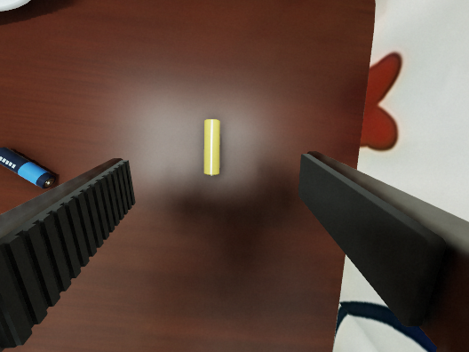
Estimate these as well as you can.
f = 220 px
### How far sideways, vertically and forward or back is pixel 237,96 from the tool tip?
1.9 cm right, 3.5 cm up, 11.1 cm forward

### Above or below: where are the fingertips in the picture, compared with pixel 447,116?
Below

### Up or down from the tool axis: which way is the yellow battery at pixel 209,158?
Down

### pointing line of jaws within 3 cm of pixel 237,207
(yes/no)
No

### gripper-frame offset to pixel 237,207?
1.8 cm right, 6.5 cm down, 8.4 cm forward

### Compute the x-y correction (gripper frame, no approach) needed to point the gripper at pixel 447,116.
14.9 cm right, 2.3 cm up

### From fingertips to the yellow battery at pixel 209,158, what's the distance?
8.4 cm

